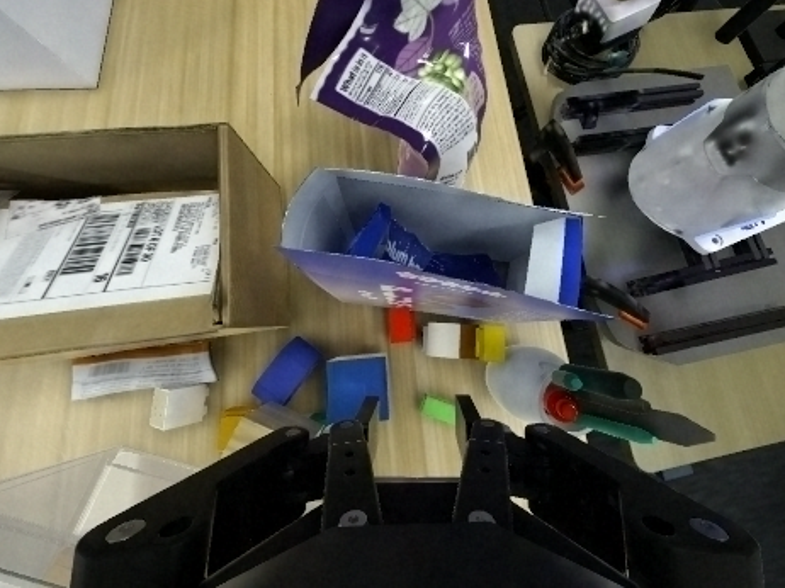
<question>gripper-frame offset to the purple snack bag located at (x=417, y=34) in cm?</question>
<answer>left: 0.1 / up: 28.3 / forward: 5.6</answer>
<question>Relative to the gripper, how far over to the left or right is the red block located at (x=398, y=318) in cm?</question>
<answer>left: 1.9</answer>
<question>In this wrist-cam shot, is the red cylinder located at (x=561, y=405) on the left or the right side of the fingers?</question>
<answer>right</answer>
